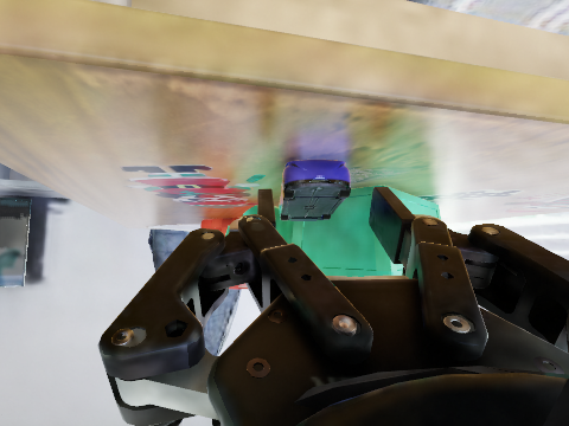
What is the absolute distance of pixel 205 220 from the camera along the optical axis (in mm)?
429

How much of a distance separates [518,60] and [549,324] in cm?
14.4

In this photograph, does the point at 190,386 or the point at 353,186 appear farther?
the point at 353,186

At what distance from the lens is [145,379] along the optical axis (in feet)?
0.24

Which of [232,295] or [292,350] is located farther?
[232,295]

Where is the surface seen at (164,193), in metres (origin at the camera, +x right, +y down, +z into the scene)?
(-0.091, -0.015, 0.242)

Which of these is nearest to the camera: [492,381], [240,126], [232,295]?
[492,381]

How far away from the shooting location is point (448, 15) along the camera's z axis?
0.577 ft

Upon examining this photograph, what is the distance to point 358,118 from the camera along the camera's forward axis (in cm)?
11.2

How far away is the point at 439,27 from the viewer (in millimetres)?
173

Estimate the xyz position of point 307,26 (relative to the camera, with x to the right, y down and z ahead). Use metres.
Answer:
(0.010, -0.083, 0.149)

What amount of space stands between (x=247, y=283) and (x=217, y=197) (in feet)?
0.47

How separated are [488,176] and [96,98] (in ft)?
0.68

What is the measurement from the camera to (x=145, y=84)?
0.08 metres

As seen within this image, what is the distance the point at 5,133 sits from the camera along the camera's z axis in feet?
0.37

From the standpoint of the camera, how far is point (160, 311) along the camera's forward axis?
8.2 cm

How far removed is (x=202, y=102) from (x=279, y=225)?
0.18 m
